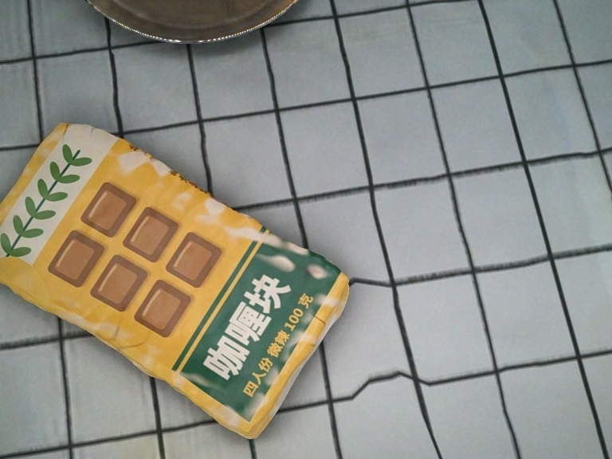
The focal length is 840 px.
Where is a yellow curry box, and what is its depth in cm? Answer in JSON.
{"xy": [67, 215], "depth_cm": 37.4}
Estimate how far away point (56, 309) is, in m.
0.364
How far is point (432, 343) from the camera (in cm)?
38.2
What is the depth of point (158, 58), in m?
0.421
